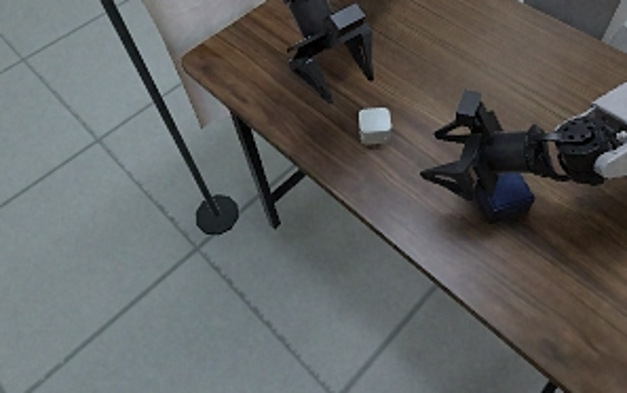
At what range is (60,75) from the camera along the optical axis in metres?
2.049

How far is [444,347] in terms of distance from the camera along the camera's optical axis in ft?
4.657

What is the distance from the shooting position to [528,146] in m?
0.630

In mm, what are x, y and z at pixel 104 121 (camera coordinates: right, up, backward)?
(-761, 293, -1910)

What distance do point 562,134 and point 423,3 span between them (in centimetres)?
55.7

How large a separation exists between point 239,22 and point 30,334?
3.588 feet

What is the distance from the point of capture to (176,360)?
1478 mm

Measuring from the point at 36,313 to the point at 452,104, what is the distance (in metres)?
1.335

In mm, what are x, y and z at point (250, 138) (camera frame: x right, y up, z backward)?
(-146, 149, -1223)

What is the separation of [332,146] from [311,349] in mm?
753

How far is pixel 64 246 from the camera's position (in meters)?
1.677

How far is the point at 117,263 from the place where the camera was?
5.354 ft

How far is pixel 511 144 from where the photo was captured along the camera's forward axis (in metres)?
0.651

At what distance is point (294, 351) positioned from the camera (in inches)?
57.30

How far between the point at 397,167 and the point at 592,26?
531mm

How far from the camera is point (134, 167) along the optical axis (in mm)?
1797

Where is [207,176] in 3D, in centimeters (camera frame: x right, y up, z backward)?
(-34.7, 8.4, -175.2)
